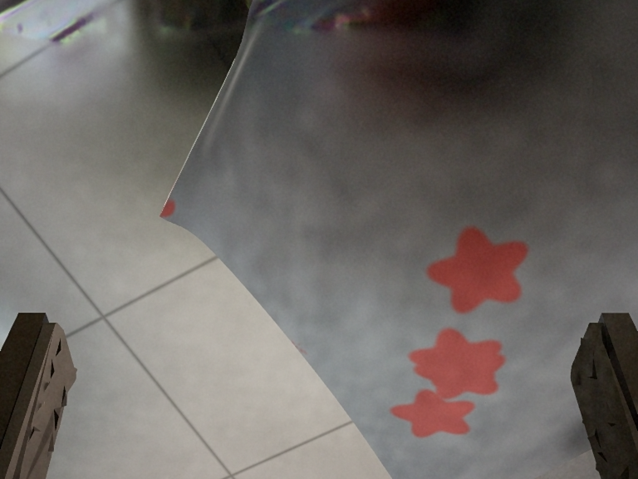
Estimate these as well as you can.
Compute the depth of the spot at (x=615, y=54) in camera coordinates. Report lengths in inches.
~14.2 inches
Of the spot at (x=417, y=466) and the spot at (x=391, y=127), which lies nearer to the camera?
The spot at (x=391, y=127)
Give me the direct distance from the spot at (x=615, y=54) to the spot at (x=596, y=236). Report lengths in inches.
~3.6 inches
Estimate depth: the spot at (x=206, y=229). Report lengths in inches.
~16.6 inches
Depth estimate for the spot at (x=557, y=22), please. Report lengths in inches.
~14.1 inches
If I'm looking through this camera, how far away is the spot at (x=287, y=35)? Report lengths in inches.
~14.4 inches
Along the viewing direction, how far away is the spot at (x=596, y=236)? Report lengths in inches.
~15.4 inches
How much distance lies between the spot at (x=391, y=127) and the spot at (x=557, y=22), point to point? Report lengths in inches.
~3.6 inches
